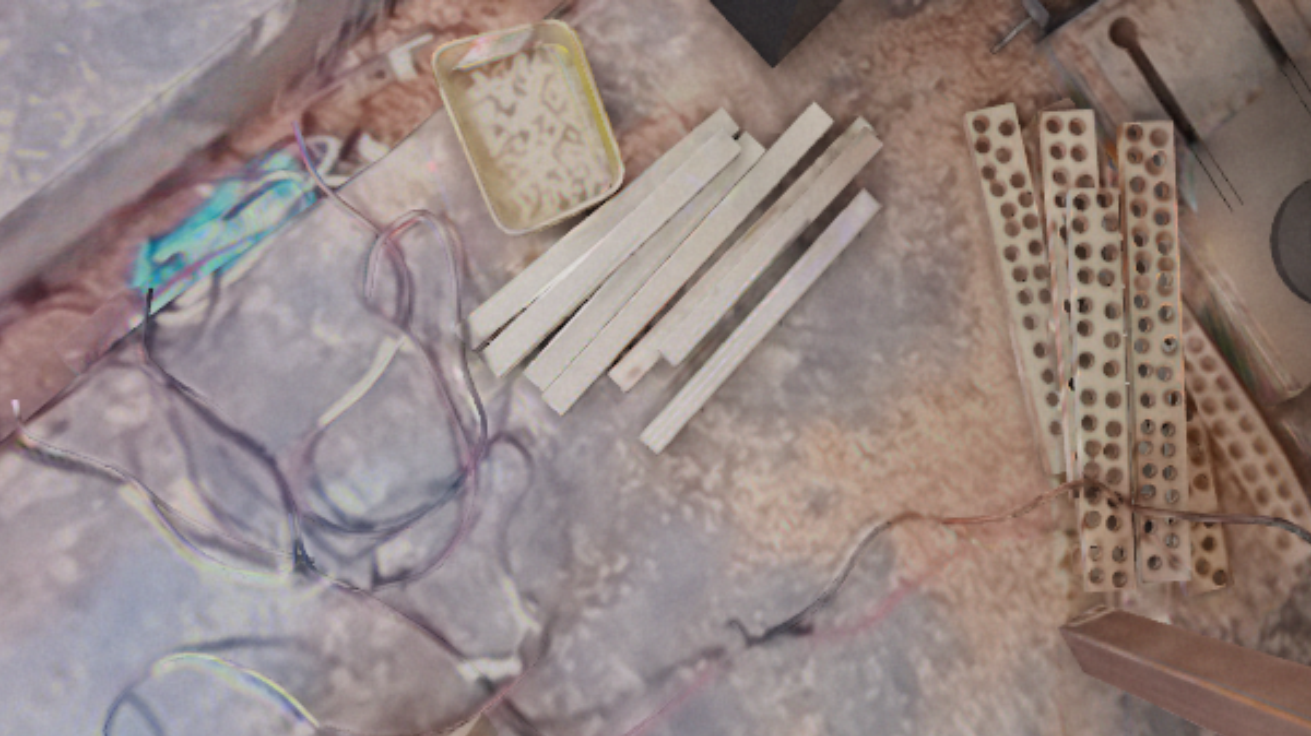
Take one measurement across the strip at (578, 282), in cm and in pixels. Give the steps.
True size ≈ 30.0 cm
Endpoints: (489, 367), (733, 138)
Apparent size = √((733 − 489)² + (367 − 138)²) = 335 px
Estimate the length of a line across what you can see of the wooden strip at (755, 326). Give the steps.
True size ≈ 31.3 cm
Endpoints: (646, 447), (873, 196)
Apparent size = √((873 − 646)² + (447 − 196)²) = 338 px
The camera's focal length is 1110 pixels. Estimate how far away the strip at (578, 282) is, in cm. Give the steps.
Distance from the camera = focal length × true size / apparent size = 1110 × 30.0 / 335 = 99.4 cm
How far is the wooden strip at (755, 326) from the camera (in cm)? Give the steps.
Distance from the camera = focal length × true size / apparent size = 1110 × 31.3 / 338 = 102.8 cm
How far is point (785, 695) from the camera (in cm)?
106.3
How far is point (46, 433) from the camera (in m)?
1.00
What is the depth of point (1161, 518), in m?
1.00
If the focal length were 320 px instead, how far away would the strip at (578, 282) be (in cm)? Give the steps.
Distance from the camera = focal length × true size / apparent size = 320 × 30.0 / 335 = 28.7 cm
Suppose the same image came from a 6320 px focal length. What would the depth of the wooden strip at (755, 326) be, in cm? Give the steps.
Distance from the camera = focal length × true size / apparent size = 6320 × 31.3 / 338 = 585.3 cm
